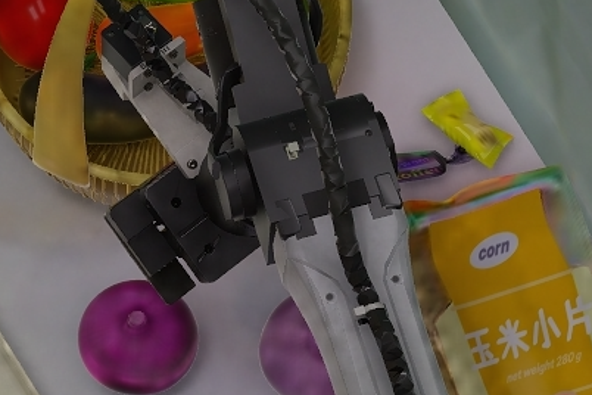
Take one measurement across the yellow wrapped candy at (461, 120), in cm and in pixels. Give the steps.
True span: about 5.5 cm
Opposite edges: (437, 100), (500, 153)
Apparent span = sqrt((500 - 437)^2 + (153 - 100)^2) = 82 px
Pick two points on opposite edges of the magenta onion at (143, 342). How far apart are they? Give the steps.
True span: about 7.6 cm
Opposite edges: (84, 312), (191, 366)
Apparent span = sqrt((191 - 84)^2 + (366 - 312)^2) = 120 px
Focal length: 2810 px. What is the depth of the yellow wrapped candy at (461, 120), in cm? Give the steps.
Depth = focal length * true span / apparent span = 2810 * 5.5 / 82 = 188.5 cm
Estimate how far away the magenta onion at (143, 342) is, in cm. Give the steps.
Depth = focal length * true span / apparent span = 2810 * 7.6 / 120 = 178.0 cm
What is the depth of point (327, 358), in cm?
135.4
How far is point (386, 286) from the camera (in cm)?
134.2
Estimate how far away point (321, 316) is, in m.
1.341
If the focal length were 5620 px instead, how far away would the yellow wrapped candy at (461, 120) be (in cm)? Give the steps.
Depth = focal length * true span / apparent span = 5620 * 5.5 / 82 = 377.0 cm
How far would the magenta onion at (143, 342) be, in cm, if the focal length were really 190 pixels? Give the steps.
Depth = focal length * true span / apparent span = 190 * 7.6 / 120 = 12.0 cm
